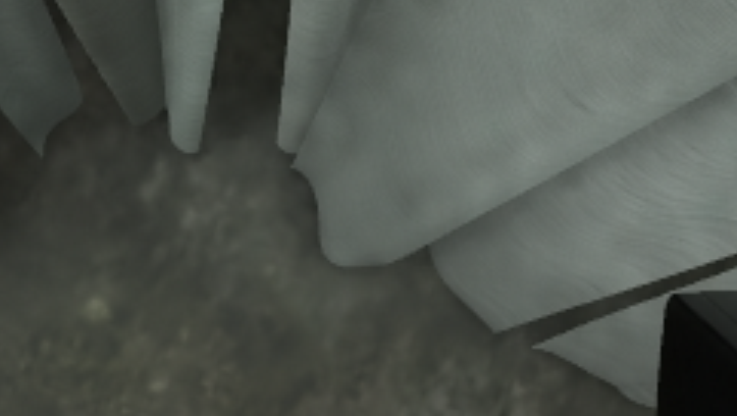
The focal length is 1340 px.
Report the depth value at pixel [96, 218].
(a) 5.79 metres
(b) 2.23 metres
(c) 3.60 metres
(d) 1.39 metres
Answer: (d)
Is pixel [68, 191] nearer the camera than pixel [371, 163], or is it the reverse?
(a) pixel [68, 191]
(b) pixel [371, 163]
Answer: (b)
Which is farther from the spot the photo was taken from, pixel [704, 41] or pixel [545, 371]?
(a) pixel [545, 371]
(b) pixel [704, 41]
Answer: (a)
Estimate the distance between the camera and pixel [230, 270].
(a) 5.78 metres
(b) 11.88 metres
(c) 1.37 metres
(d) 2.82 metres
Answer: (c)
